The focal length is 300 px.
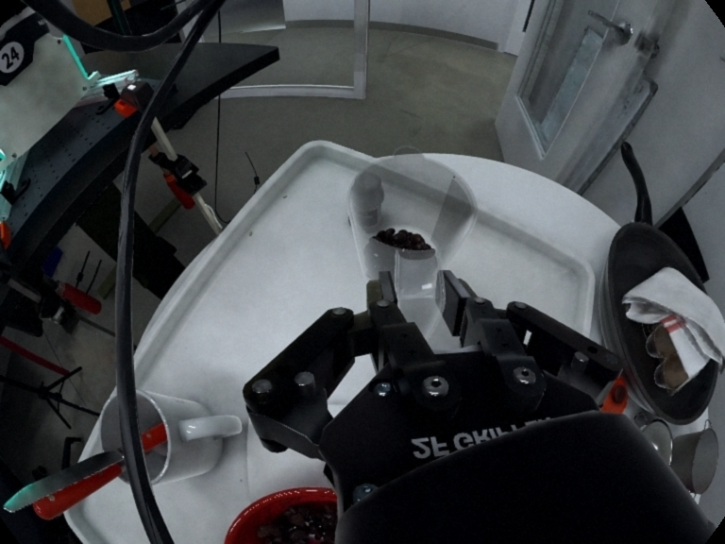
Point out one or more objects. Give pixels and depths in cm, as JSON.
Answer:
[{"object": "red handled knife", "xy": [91, 469], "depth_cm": 11.6}, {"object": "white cloth", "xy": [692, 323], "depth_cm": 22.0}]

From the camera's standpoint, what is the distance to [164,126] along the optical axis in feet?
0.774

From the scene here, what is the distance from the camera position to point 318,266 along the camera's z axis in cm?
34.0

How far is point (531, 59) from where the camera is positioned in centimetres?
106.9

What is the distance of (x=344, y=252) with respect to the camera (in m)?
0.349

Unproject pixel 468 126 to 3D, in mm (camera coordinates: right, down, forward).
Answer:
(664, -912, 1655)

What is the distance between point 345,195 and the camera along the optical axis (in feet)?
1.283

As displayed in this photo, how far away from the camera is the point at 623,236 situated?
338 mm

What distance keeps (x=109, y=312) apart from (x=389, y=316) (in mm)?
1507

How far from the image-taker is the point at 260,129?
1590 mm

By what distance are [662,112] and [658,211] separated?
0.990 feet

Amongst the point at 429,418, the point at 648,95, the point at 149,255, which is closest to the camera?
the point at 429,418

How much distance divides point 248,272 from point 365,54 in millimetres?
1716

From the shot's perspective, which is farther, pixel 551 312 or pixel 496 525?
pixel 551 312

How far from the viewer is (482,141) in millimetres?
1588

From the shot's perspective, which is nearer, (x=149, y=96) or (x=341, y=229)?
(x=149, y=96)

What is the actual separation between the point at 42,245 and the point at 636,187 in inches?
31.87

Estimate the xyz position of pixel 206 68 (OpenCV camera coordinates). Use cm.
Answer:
(-19.6, -25.5, 28.2)
